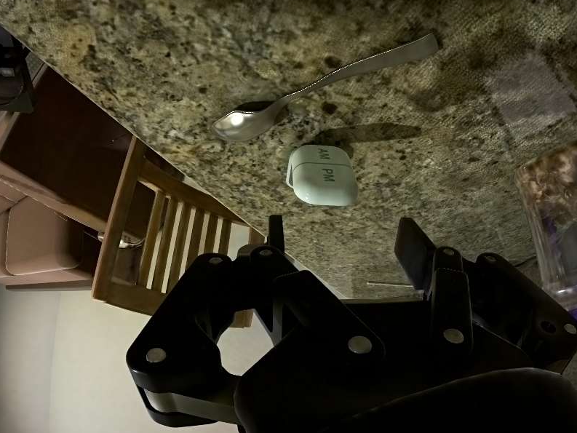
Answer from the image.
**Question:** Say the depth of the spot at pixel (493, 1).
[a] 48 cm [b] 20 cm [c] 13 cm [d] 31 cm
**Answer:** c

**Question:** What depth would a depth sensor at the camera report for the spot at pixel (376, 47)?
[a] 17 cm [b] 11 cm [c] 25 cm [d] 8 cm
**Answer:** a

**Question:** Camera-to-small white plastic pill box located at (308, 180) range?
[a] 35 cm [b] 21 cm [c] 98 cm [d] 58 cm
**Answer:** b

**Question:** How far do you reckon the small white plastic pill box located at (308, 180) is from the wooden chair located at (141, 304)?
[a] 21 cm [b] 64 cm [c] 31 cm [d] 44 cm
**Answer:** b

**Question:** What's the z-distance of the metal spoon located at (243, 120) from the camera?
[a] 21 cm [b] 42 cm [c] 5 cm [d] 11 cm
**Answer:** a

